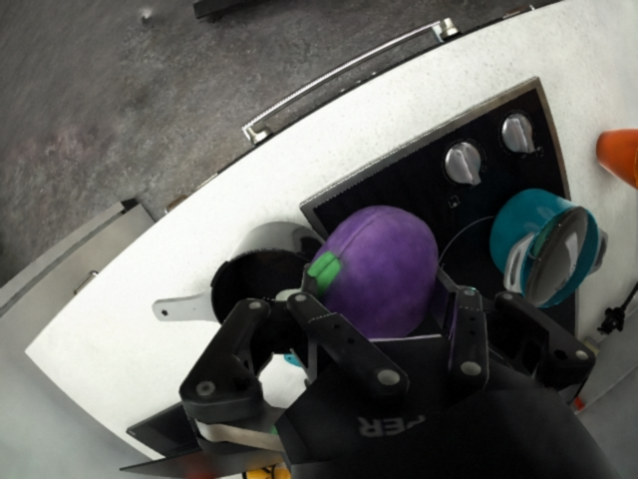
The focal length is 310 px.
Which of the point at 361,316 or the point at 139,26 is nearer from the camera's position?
the point at 361,316

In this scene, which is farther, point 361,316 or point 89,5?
point 89,5

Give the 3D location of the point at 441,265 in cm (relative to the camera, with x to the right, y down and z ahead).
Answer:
(13.8, 3.0, 32.8)

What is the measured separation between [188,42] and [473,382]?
1.296 metres

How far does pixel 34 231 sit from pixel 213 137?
1.297 meters

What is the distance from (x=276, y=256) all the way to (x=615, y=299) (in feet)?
2.015

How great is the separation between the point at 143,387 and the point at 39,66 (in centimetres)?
161.0

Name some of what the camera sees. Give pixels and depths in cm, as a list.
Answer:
- oven door [377, 51]: 48.5 cm
- stove knob [521, 138]: 25.3 cm
- teal pot [507, 238]: 26.6 cm

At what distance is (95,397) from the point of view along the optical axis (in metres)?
0.455

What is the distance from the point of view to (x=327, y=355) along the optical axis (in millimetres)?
103

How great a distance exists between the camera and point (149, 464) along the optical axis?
36.5 centimetres

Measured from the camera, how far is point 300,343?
0.125 metres

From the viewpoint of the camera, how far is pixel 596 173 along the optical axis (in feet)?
0.933

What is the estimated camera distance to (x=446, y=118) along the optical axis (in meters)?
0.267

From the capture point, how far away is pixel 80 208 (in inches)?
46.99

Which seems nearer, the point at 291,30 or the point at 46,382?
the point at 46,382

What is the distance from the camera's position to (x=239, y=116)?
1069 mm

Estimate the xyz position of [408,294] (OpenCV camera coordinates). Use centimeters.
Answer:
(4.2, 2.6, 13.7)
